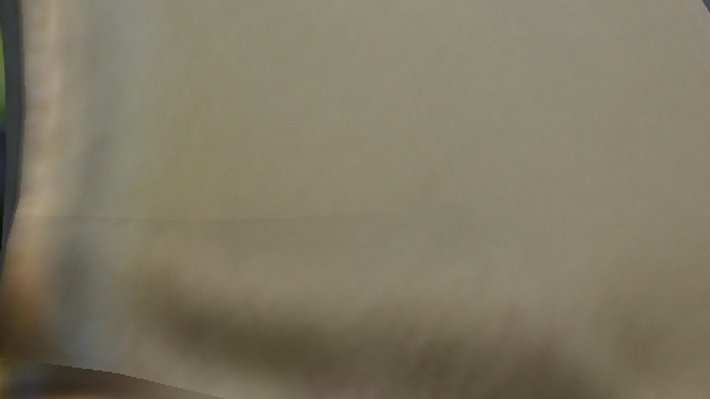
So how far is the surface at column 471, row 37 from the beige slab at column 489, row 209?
Approximately 3.8cm

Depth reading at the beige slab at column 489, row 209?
Approximately 25.1cm

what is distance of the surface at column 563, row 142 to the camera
Approximately 27.0cm

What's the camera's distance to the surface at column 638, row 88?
Approximately 28.8cm

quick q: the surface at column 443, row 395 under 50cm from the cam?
Yes

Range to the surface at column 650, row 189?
Approximately 27.4cm

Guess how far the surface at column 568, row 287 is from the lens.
Approximately 25.0cm

